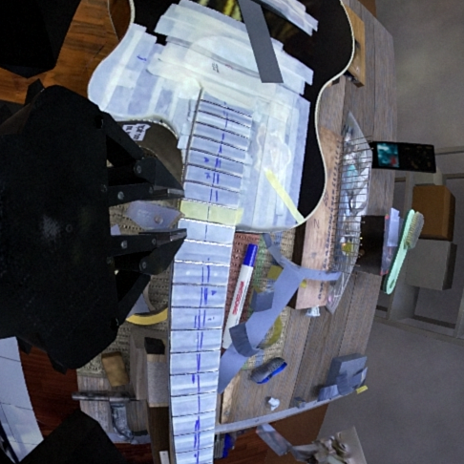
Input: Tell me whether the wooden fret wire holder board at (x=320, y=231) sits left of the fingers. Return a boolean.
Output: false
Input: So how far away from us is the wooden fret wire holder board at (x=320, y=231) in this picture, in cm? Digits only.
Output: 40.4
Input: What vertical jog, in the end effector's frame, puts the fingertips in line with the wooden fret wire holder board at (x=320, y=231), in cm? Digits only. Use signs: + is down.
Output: +3.8
